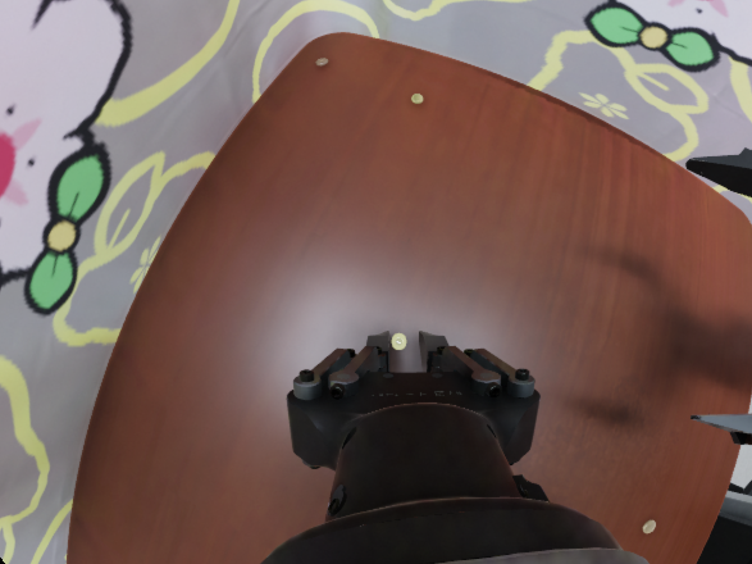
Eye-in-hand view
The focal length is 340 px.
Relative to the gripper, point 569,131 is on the right.
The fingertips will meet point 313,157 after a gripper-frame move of 74 mm to the left, 133 mm up and 55 mm forward.
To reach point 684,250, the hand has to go right.
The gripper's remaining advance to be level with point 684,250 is 25 mm.
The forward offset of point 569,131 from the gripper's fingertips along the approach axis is 71 mm.
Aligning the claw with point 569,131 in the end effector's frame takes 164 mm to the right and 169 mm up.
